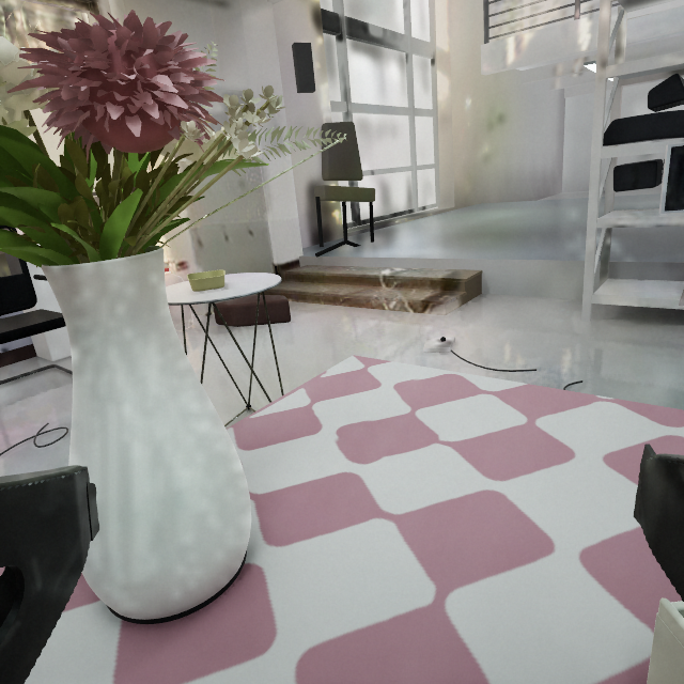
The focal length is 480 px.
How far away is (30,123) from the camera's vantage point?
0.23 meters

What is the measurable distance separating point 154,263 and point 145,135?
0.06m

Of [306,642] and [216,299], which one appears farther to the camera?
[216,299]

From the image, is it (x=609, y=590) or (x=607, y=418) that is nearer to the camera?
(x=609, y=590)

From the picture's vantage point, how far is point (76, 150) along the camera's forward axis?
0.687 ft

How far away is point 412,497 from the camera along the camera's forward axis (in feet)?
1.19

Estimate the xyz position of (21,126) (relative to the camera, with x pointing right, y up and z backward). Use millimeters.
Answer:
(-148, 99, -223)

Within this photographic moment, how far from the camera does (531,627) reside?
25.3cm

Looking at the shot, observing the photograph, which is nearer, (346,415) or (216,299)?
(346,415)

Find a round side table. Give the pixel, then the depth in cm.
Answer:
(246,280), 196.1 cm

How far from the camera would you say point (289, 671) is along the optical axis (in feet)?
0.80

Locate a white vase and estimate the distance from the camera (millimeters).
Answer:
(190, 492), 260 millimeters

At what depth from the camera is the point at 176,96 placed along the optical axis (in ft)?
0.66

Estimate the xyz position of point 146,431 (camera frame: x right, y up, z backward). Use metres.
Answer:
(-0.101, -0.046, -0.249)

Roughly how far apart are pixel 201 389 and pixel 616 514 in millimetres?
284

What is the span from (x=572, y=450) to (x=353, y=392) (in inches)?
9.28

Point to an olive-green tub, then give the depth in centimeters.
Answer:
(202, 282), 181.9 centimeters

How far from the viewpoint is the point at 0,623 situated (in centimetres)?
6.3

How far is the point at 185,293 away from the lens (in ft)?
6.00

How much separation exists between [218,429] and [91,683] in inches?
5.53
